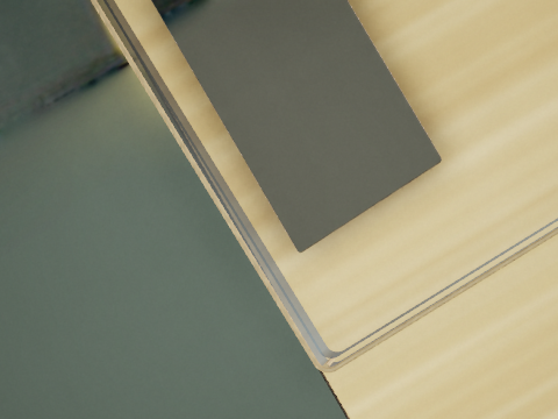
<question>Camera-to-dark grey rectangle near (x=313, y=54) range, in metres? Roughly is fine.</question>
<answer>0.40</answer>
<question>Need depth of pixel (x=360, y=128) from the camera. Give it in metres. Roughly is fine.</question>
<answer>0.40</answer>
<question>Checking: how far is the dark grey rectangle near (x=313, y=54) from pixel (x=360, y=128), in metres? Roughly is fine.</question>
<answer>0.02</answer>
<question>Tell me how far into the scene pixel (x=370, y=118) sits, measured from the camera. Give it in metres. Roughly is fine.</question>
<answer>0.40</answer>
<question>So how far away from us is pixel (x=315, y=14) in this picture, in metres? Roughly is fine.</question>
<answer>0.40</answer>
<question>Pixel (x=350, y=164) is how far from the camera, in metres? Roughly is fine.</question>
<answer>0.40</answer>
